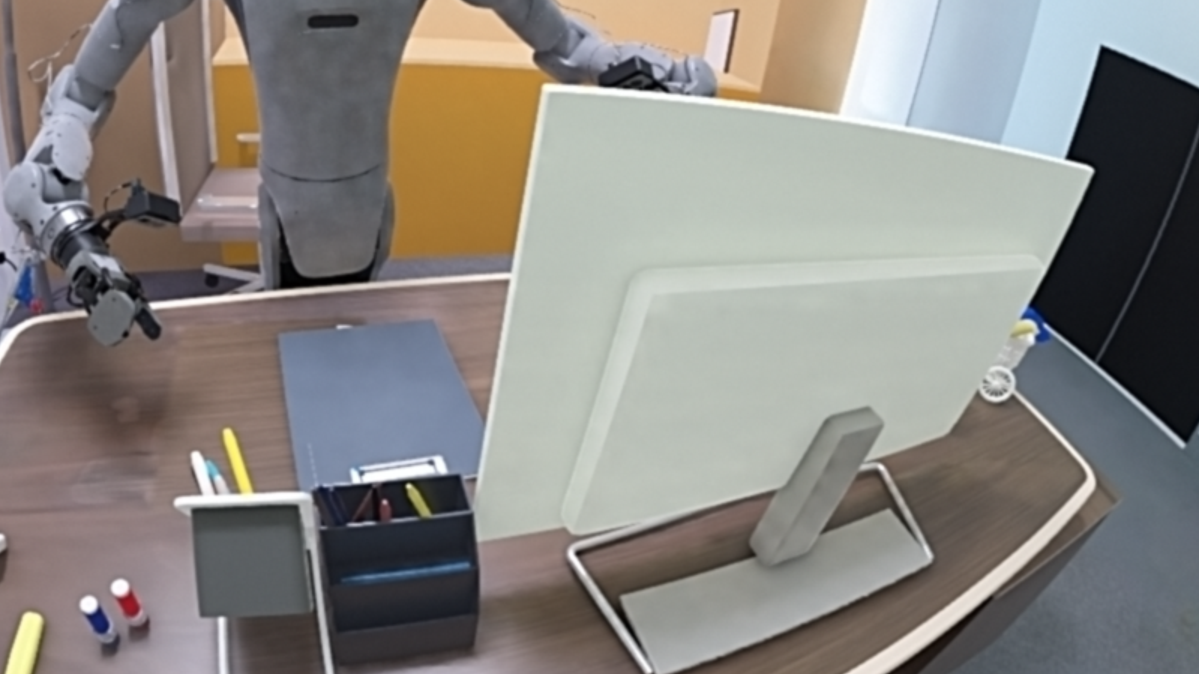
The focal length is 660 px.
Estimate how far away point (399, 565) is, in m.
0.521
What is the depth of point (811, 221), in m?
0.463
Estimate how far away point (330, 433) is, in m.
0.774
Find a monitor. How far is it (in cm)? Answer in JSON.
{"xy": [791, 264], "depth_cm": 47.3}
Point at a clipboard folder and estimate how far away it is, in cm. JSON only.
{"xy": [416, 383], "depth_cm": 87.7}
